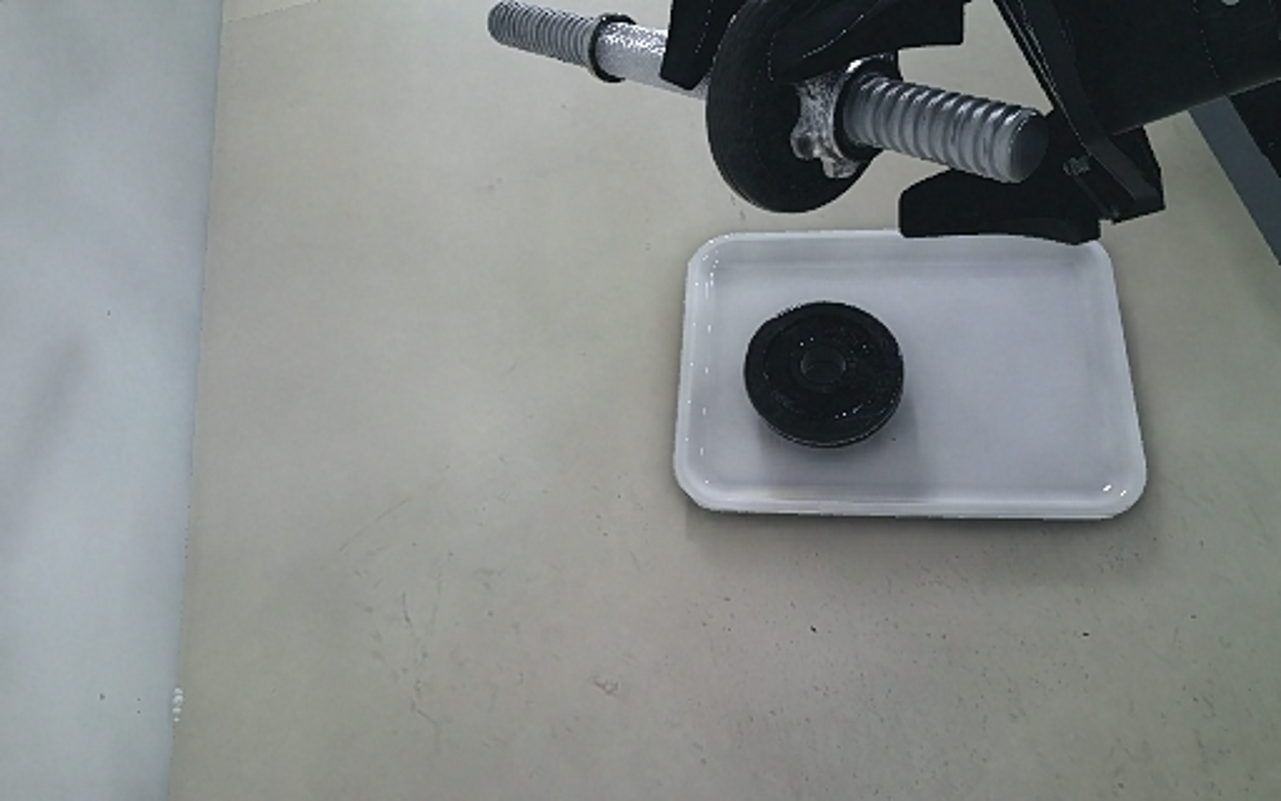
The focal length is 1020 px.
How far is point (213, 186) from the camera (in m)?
0.797
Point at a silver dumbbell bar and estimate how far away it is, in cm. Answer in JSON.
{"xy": [909, 118], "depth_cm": 35.4}
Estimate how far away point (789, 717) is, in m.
0.544
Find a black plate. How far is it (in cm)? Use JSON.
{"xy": [814, 409], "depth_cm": 59.6}
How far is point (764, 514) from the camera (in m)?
0.602
